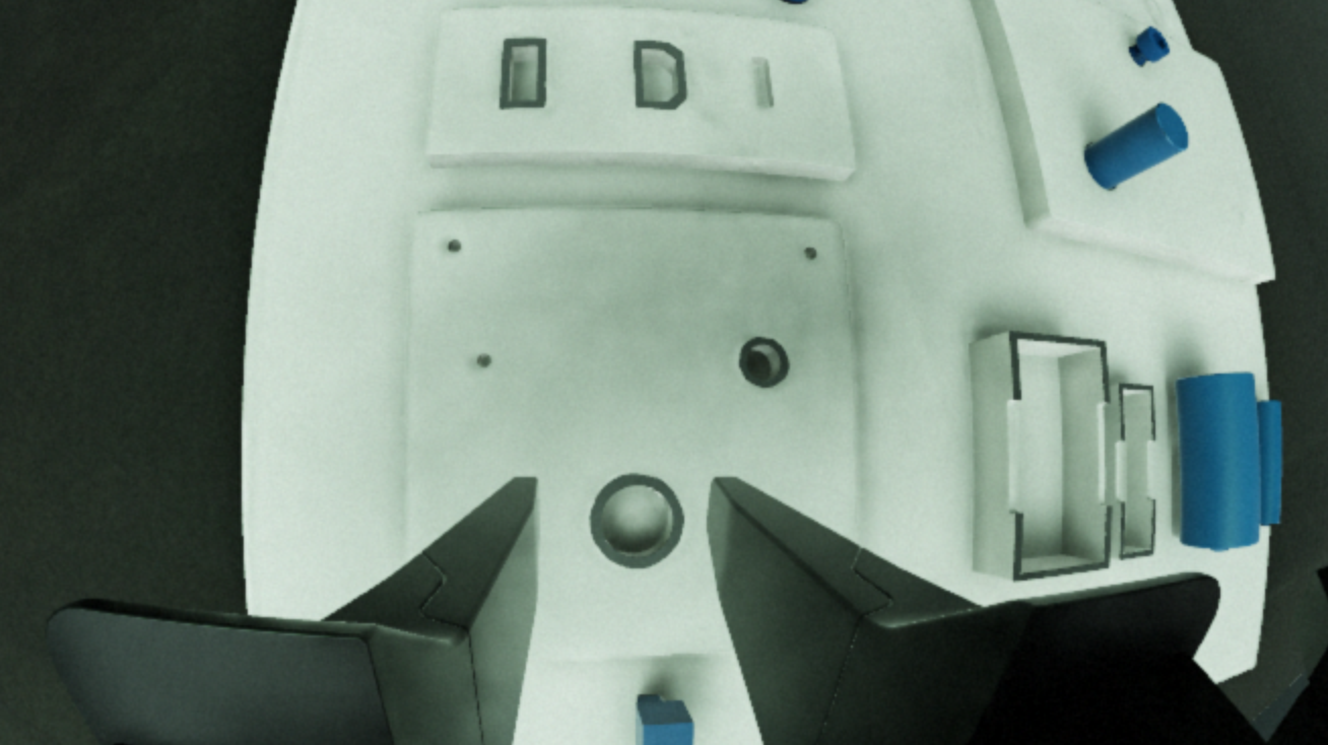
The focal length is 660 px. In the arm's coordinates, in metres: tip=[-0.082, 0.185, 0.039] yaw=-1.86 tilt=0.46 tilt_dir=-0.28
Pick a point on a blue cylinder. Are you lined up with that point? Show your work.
Blue cylinder: pixel (1117, 163)
Where the gripper would land: (608, 494)
Error right in the image ~ 0.159 m
Error up in the image ~ 0.100 m
Image right, in the arm's axes = (cos(yaw), sin(yaw)) = (cos(-1.86), sin(-1.86)) = (-0.285, -0.958)
Image up, in the arm's axes = (-sin(yaw), cos(yaw)) = (0.958, -0.285)
Move = error right * image right + error up * image up = 0.159 * (-0.285, -0.958) + 0.100 * (0.958, -0.285) = (0.050, -0.181) m
Goal = tip + move = (-0.082, 0.185) + (0.050, -0.181) = (-0.032, 0.004) m
Distance to move = sqrt(0.050**2 + (-0.181)**2) = 0.188 m
Lined up (within 0.02 m)? 0.188 >= 0.02, so no
